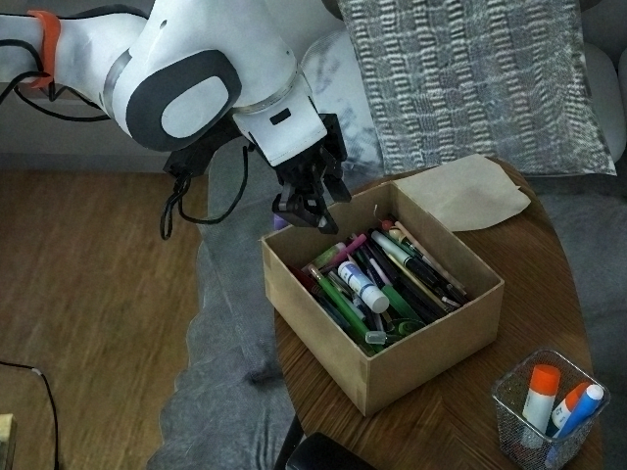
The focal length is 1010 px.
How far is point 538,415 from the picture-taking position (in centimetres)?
109.6

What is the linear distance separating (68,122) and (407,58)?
4.187 feet

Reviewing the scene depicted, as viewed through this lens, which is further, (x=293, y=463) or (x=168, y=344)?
(x=168, y=344)

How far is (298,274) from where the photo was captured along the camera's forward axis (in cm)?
127.3

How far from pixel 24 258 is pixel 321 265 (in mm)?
1648

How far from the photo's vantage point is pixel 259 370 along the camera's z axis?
177.7cm

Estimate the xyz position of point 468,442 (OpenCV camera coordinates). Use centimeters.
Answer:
(17.6, 23.5, 114.9)

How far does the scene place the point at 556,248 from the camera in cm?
136.6

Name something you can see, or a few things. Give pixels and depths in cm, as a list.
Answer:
- glue stick (347, 270): 126.1 cm
- dark marker (386, 262): 128.5 cm
- mesh basket (520, 463): 111.9 cm

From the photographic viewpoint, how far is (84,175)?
296.9 cm

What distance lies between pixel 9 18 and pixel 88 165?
6.863ft

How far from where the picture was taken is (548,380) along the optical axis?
1.084m

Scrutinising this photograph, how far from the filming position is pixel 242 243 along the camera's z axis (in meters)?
2.012

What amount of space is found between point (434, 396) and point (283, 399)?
0.592 metres

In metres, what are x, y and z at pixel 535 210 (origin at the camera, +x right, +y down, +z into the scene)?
(0.311, -0.035, 1.421)

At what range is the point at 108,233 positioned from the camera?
2784 mm

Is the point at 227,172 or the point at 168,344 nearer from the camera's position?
the point at 227,172
